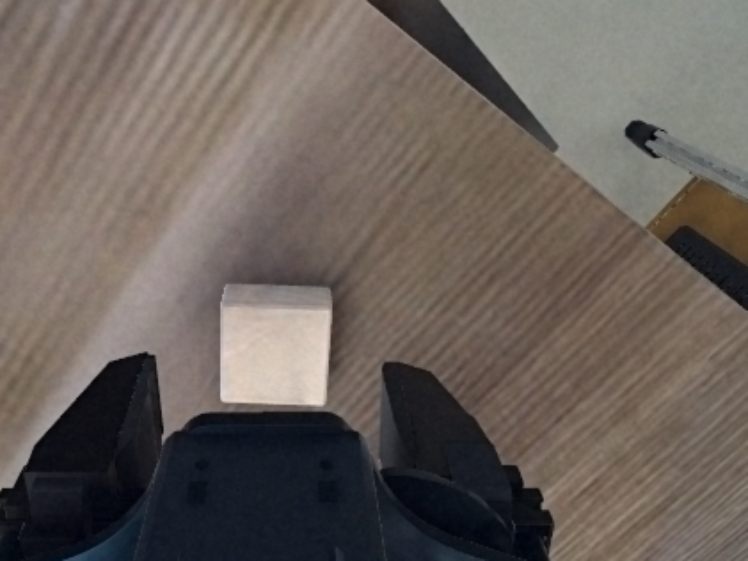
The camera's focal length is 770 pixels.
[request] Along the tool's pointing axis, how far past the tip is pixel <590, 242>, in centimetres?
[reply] 4.2 cm ahead.
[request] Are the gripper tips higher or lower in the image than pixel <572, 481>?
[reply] In the image, the gripper tips appear higher than pixel <572, 481>.
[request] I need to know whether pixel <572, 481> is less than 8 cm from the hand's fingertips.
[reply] no
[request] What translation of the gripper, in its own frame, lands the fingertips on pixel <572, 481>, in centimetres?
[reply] You'd move 9.3 cm right, 5.5 cm down and 4.1 cm forward.
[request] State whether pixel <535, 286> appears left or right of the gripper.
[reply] From what I can see, right.
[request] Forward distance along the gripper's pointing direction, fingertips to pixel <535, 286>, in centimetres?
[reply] 4.2 cm forward.
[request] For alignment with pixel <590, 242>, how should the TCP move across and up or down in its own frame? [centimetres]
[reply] In gripper coordinates, pointing the fingers straight at pixel <590, 242> calls for a shift of 8.6 cm right and 2.5 cm up.
